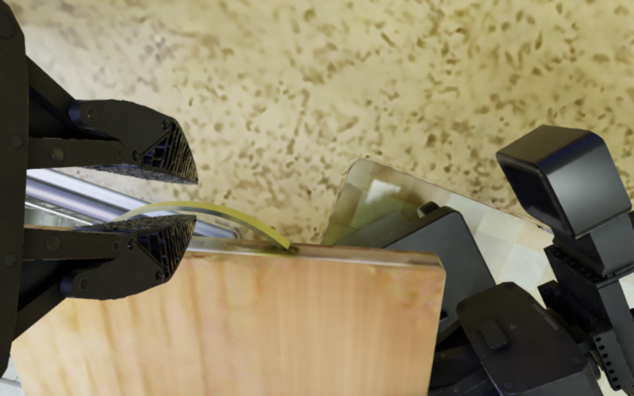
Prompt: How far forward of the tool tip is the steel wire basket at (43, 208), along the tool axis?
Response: It's 5.4 inches.

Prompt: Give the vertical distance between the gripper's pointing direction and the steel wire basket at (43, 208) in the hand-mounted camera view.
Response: It's 0.3 inches down.

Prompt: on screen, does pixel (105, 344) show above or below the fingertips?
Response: Pixel (105, 344) appears below the fingertips in the image.

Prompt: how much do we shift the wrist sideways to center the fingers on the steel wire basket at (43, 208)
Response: Probably 9.2 inches to the left.

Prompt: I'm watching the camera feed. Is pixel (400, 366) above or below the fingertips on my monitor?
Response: In the image, pixel (400, 366) is below the fingertips.

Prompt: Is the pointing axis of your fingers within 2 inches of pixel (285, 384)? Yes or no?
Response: no

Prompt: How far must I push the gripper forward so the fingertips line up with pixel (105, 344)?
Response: Roughly 0.9 inches.

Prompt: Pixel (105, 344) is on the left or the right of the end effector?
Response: Left!

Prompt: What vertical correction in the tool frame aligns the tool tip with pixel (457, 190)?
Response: That's 0.4 inches up, gripper frame.

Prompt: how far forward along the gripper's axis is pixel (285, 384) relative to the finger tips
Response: Something like 1.0 inches.

